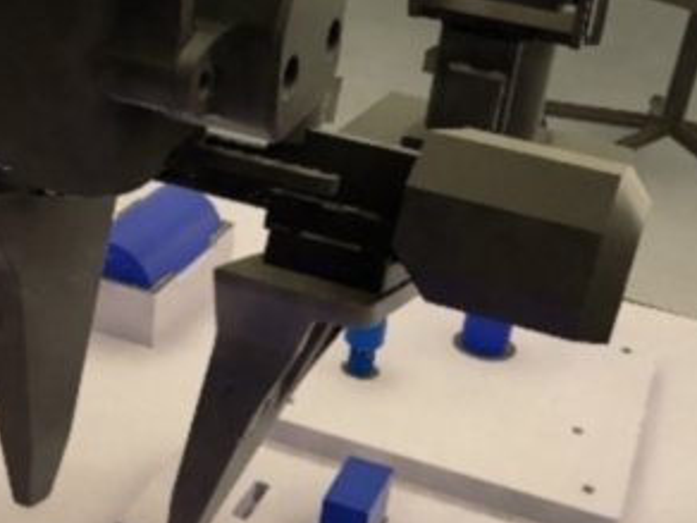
measured distance the point at (63,323) to the point at (103,182) (mm) = 98
measured distance the point at (416,311) to the point at (325,39) (mm) = 245
measured distance the point at (182,423) to the point at (454,268) (mm) = 169
the point at (416,311) vs the point at (103,182) farther = point at (416,311)
